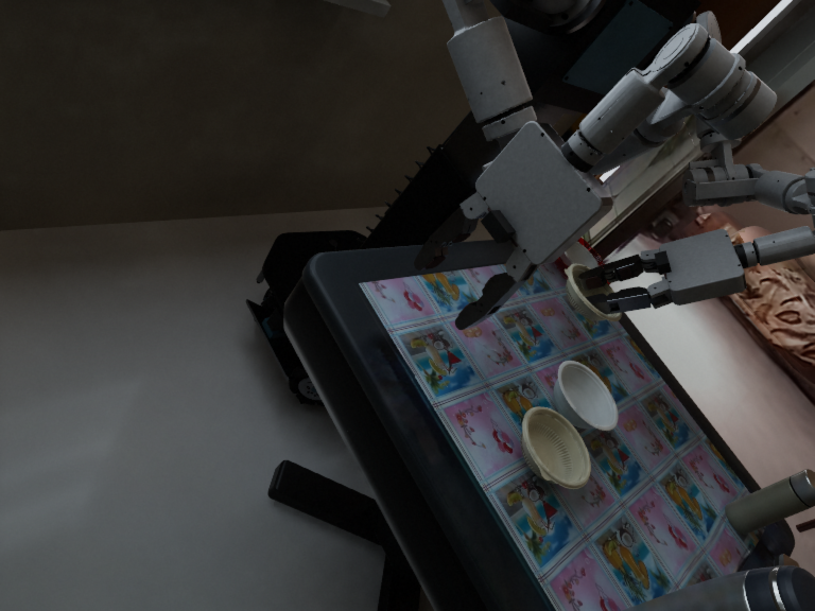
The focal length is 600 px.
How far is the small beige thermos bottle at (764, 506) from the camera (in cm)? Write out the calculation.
Real size ≈ 14.7 cm
Edge pixels: (730, 522), (796, 493)
Apparent size = sqrt((796 - 730)^2 + (522 - 493)^2) = 72 px
Distance = focal length * real size / apparent size = 600 * 14.7 / 72 = 122.5 cm
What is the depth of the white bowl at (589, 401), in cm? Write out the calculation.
Real size ≈ 14.4 cm
Edge pixels: (558, 374), (613, 429)
Apparent size = sqrt((613 - 558)^2 + (429 - 374)^2) = 78 px
Distance = focal length * real size / apparent size = 600 * 14.4 / 78 = 110.8 cm
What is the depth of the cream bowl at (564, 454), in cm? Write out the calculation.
Real size ≈ 14.5 cm
Edge pixels: (523, 419), (586, 482)
Apparent size = sqrt((586 - 523)^2 + (482 - 419)^2) = 89 px
Distance = focal length * real size / apparent size = 600 * 14.5 / 89 = 97.8 cm
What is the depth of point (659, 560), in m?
1.048
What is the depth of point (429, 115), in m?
2.178
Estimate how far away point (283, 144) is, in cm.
185.3
